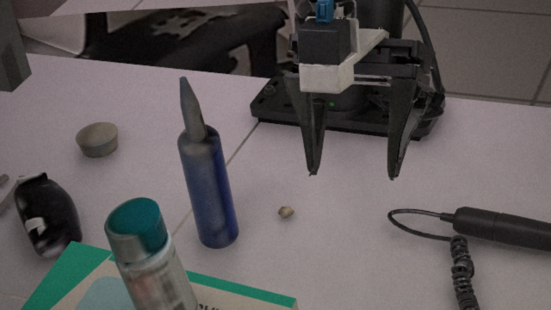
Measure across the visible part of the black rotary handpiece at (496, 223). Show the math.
Actual size ≈ 2.6 cm
Edge pixels: (493, 241), (499, 212)
Apparent size = sqrt((499 - 493)^2 + (241 - 212)^2) = 30 px
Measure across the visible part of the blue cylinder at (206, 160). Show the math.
Actual size ≈ 3.7 cm
Edge pixels: (182, 167), (223, 157)
Apparent size = sqrt((223 - 182)^2 + (167 - 157)^2) = 42 px
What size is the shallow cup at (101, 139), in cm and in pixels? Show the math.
Actual size ≈ 4.4 cm
Edge pixels: (76, 141), (117, 138)
Apparent size = sqrt((117 - 76)^2 + (141 - 138)^2) = 41 px
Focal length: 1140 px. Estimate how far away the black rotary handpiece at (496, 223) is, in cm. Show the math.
Depth = focal length * actual size / apparent size = 1140 * 2.6 / 30 = 98.8 cm
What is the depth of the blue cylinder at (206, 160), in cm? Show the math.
Depth = focal length * actual size / apparent size = 1140 * 3.7 / 42 = 100.4 cm
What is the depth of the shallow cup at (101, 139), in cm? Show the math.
Depth = focal length * actual size / apparent size = 1140 * 4.4 / 41 = 122.3 cm
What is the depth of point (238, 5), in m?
2.14
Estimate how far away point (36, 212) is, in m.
1.08
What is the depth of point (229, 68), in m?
2.07
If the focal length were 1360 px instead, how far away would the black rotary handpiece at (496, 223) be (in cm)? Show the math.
Depth = focal length * actual size / apparent size = 1360 * 2.6 / 30 = 117.9 cm
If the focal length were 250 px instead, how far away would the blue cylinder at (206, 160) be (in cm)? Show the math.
Depth = focal length * actual size / apparent size = 250 * 3.7 / 42 = 22.0 cm
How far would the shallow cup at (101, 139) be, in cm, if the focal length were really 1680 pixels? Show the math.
Depth = focal length * actual size / apparent size = 1680 * 4.4 / 41 = 180.3 cm
